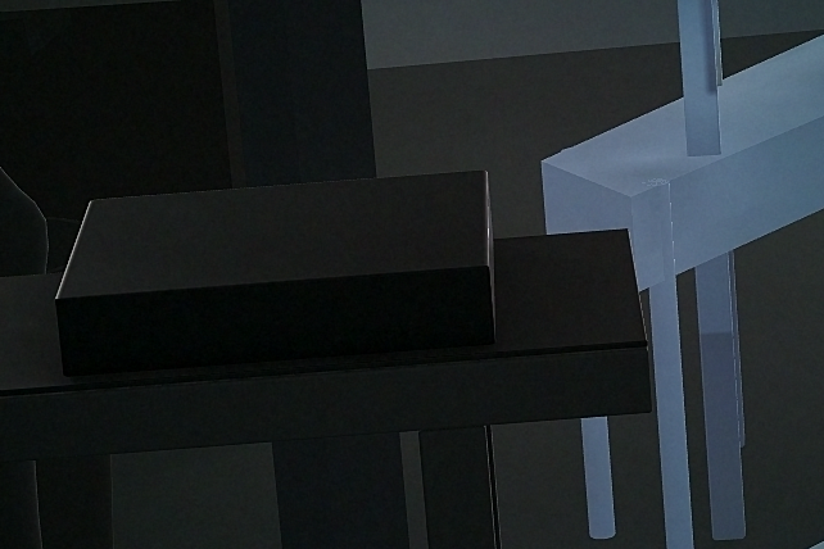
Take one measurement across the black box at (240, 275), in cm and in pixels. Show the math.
Actual size ≈ 26.2 cm
Edge pixels: (58, 290), (494, 256)
Size in pixels = √((494 - 58)² + (290 - 256)²) = 437 px
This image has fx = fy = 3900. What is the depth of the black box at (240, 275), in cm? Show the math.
Distance = focal length × actual size / size in pixels = 3900 × 26.2 / 437 = 233.8 cm
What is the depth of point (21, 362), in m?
2.371
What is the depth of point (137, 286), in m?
2.333
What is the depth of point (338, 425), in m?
2.322
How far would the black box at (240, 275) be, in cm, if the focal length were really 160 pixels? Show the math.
Distance = focal length × actual size / size in pixels = 160 × 26.2 / 437 = 9.6 cm
